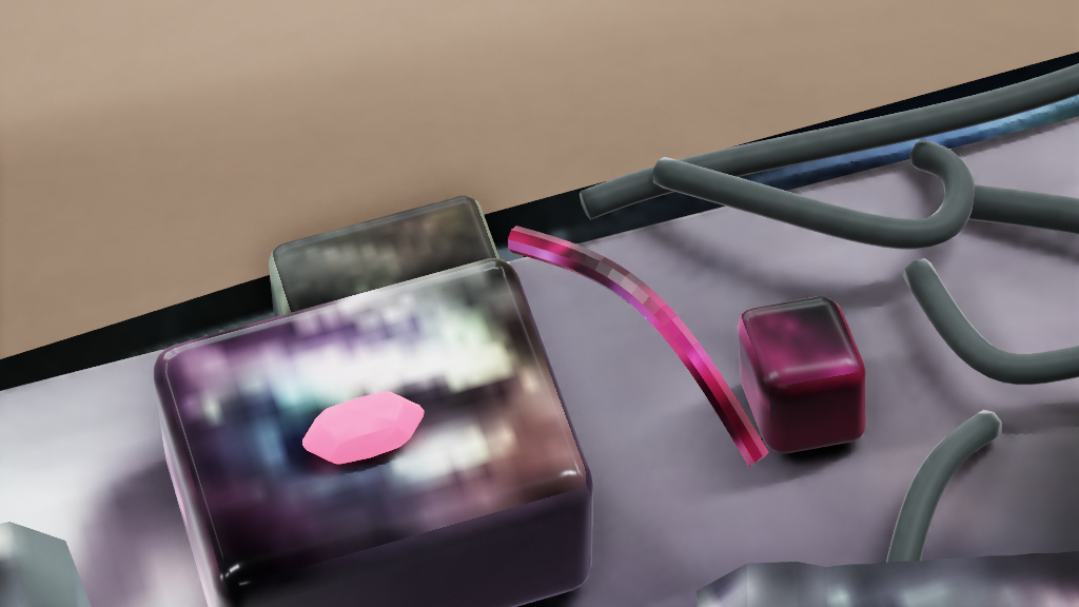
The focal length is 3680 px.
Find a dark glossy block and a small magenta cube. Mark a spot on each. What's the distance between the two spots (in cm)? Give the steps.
Dark glossy block: pixel (467, 450), depth ~ 47.5 cm
Small magenta cube: pixel (799, 400), depth ~ 49.2 cm
Offset across the image ~ 4.4 cm
Depth offset = 49.2 - 47.5 = 1.7 cm
Total distance = sqrt(offset across the image**2 + depth offset**2) = sqrt(4.4**2 + 1.7**2) = 4.7 cm
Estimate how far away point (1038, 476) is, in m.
0.502
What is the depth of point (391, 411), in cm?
47.1
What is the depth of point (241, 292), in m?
0.526
